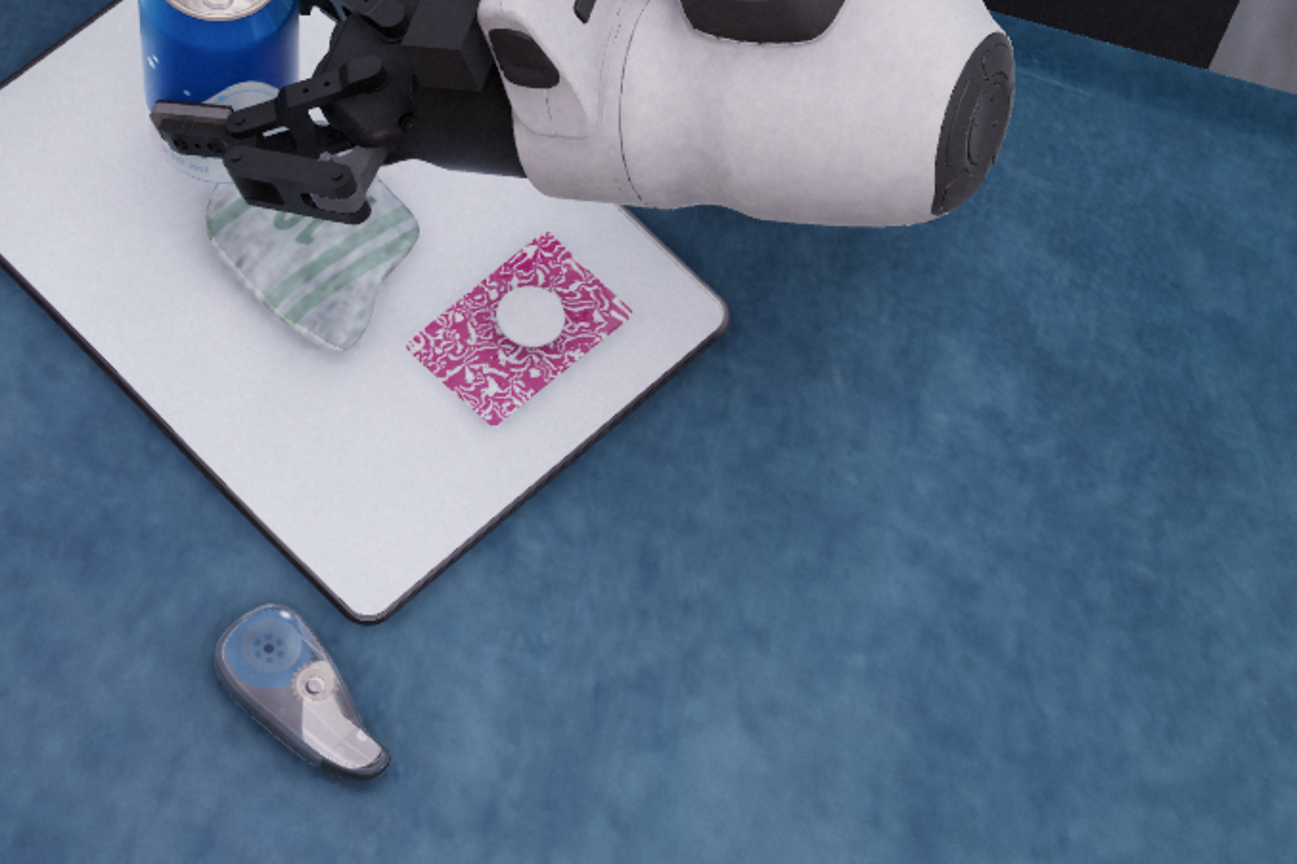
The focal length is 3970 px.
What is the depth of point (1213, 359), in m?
1.732
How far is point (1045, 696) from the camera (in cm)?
164.1
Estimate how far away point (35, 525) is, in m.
1.655
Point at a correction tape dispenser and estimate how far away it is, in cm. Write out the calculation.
Position in the image: (250, 658)
Opposite edges: (238, 619), (360, 781)
Size in pixels = √((360 − 238)² + (781 − 619)²) = 203 px
Real size ≈ 8.4 cm
Depth = focal length × real size ÷ size in pixels = 3970 × 8.4 ÷ 203 = 164.3 cm
